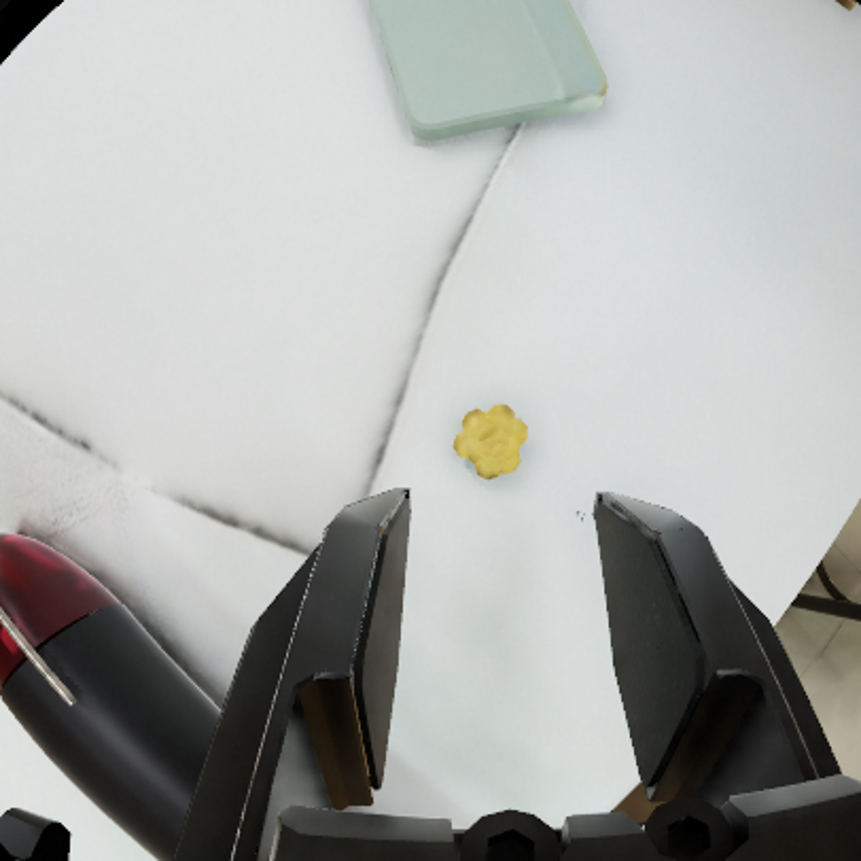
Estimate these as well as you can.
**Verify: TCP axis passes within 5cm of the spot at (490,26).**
No

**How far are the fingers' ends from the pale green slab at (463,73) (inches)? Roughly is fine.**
Approximately 4in

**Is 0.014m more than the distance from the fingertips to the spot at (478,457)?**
No

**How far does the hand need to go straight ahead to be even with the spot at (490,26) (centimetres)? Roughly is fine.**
Approximately 8cm

